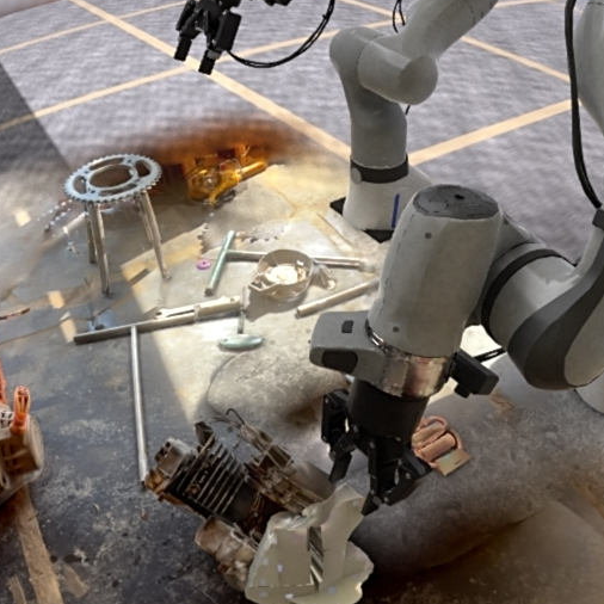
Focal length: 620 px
Measured from the camera, the spot at pixel x=102, y=247 is 1080 millimetres away.
The camera is separated from the engine at x=186, y=474 by 675 millimetres.
Seen from the camera, the spot at pixel x=216, y=18 lies at a depth of 866 millimetres.
The depth of the spot at pixel x=395, y=142 is 1133 millimetres.
The spot at pixel x=419, y=361 sits 515 millimetres from the camera.
The distance between the lens and the spot at pixel x=296, y=289 is 1084 millimetres.
